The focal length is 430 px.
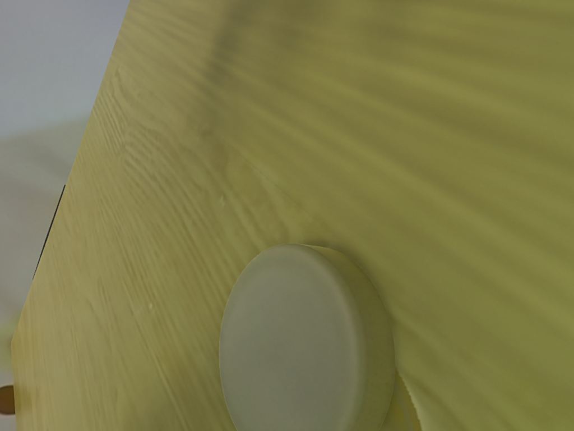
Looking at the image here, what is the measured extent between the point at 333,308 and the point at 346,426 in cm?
3.6

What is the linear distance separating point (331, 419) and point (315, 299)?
0.039m

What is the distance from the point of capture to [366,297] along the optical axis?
0.145m

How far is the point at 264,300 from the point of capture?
173mm

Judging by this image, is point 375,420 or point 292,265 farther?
point 292,265

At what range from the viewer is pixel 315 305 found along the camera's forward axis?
0.152 metres

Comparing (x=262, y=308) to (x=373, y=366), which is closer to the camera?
(x=373, y=366)

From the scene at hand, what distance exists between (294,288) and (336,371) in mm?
35

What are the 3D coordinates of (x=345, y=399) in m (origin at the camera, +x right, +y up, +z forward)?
(0.019, -0.058, 0.135)

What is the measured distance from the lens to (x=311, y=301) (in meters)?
0.153

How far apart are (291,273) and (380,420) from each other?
2.32 inches

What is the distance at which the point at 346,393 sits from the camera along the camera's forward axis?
5.31 inches

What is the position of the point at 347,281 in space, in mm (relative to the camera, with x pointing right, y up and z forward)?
(20, -22, 145)

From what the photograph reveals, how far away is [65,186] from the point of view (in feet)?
1.662

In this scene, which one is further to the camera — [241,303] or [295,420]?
[241,303]

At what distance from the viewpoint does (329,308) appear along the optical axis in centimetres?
14.6

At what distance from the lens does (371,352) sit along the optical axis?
0.135m
